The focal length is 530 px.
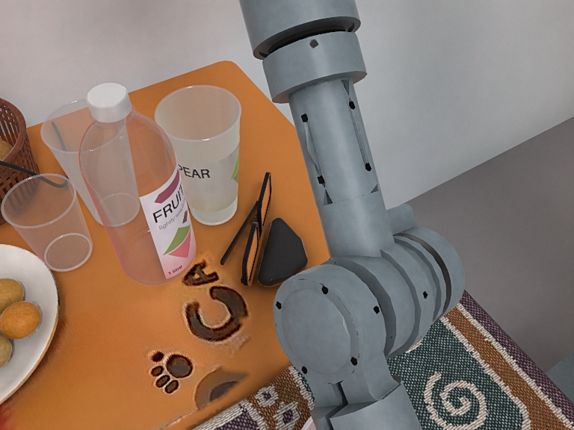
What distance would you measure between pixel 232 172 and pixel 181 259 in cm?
10.6

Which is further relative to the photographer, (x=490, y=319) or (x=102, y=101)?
(x=490, y=319)

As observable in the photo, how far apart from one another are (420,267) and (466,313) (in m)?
0.323

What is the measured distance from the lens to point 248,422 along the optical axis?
453 millimetres

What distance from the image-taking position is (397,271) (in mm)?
235

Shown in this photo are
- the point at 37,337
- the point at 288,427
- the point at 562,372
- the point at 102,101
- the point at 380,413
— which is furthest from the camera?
the point at 562,372

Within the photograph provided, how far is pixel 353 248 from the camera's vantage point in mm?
239

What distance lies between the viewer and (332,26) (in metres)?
0.235

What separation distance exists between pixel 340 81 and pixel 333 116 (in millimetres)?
16

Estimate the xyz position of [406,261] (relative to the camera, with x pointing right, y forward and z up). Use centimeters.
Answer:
(5.4, 23.8, -2.1)

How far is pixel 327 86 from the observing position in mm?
236

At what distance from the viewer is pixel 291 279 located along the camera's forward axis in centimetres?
22.7

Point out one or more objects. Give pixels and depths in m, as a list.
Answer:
- black pouch [280, 262]: 0.570 m
- short plastic tumbler [34, 216]: 0.571 m
- small orange [16, 320]: 0.504 m
- spectacles [256, 228]: 0.562 m
- large empty juice bottle [150, 195]: 0.459 m

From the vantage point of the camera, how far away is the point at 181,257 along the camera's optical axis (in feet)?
1.800

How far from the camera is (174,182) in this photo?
48.0 cm

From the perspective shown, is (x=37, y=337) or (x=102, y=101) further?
(x=37, y=337)

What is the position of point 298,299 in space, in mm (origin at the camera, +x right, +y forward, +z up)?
(5, 223, -36)

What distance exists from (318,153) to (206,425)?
0.310m
